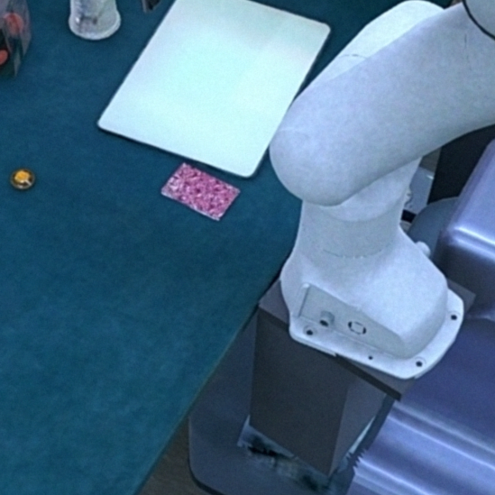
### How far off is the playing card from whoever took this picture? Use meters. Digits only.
1.60

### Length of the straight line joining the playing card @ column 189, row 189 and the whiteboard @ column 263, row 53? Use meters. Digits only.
0.26

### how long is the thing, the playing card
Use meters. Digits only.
0.09

